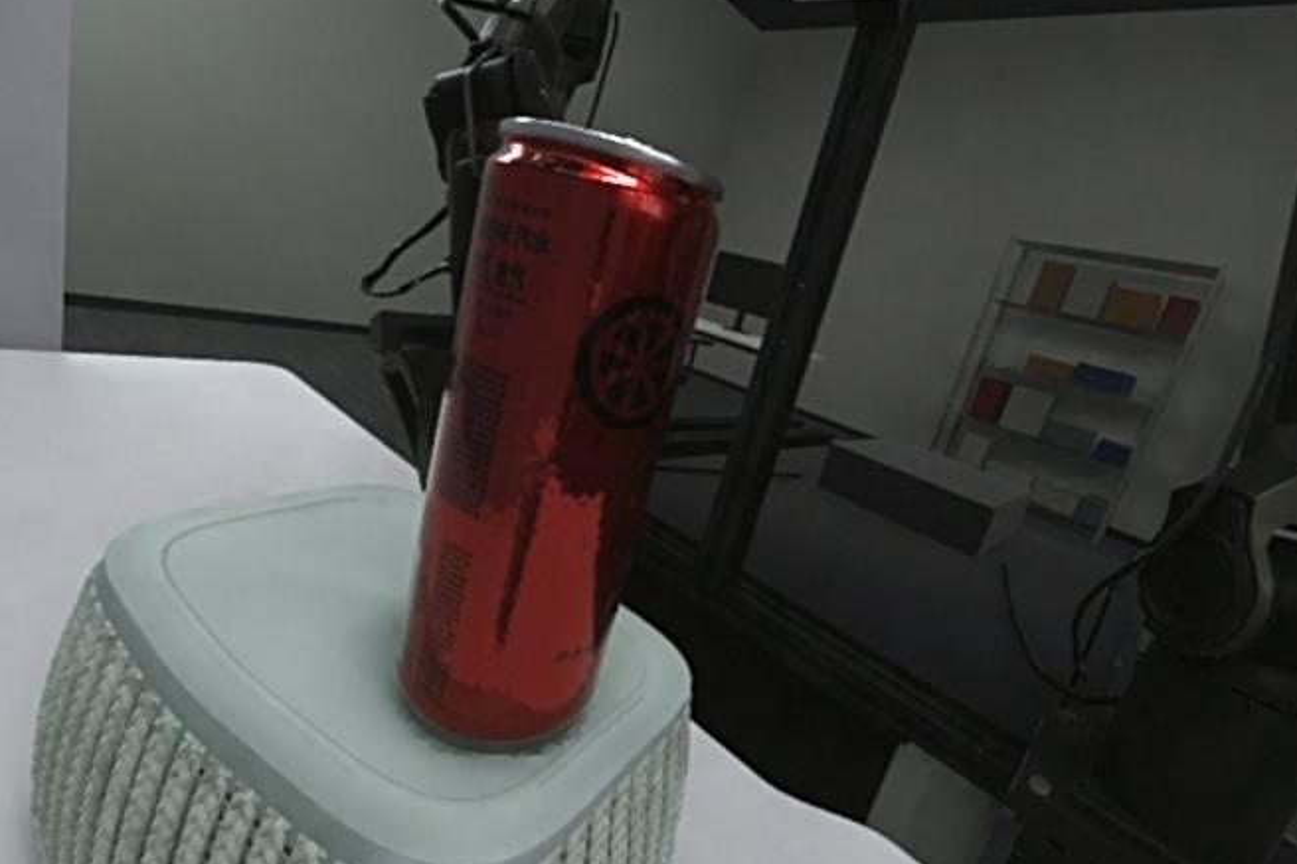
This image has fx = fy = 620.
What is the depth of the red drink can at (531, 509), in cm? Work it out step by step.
Physical span ~ 14.5 cm
Opposite edges: (475, 752), (617, 138)
Apparent span = sqrt((617 - 475)**2 + (752 - 138)**2) = 630 px
Depth = focal length * physical span / apparent span = 620 * 14.5 / 630 = 14.3 cm
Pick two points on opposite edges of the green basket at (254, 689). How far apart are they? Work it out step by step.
Physical span ~ 18.9 cm
Opposite edges: (32, 836), (676, 836)
Apparent span = 676 - 32 = 644 px
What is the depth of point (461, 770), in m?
0.150
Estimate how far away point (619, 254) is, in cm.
12.4
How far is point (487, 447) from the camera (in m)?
0.135
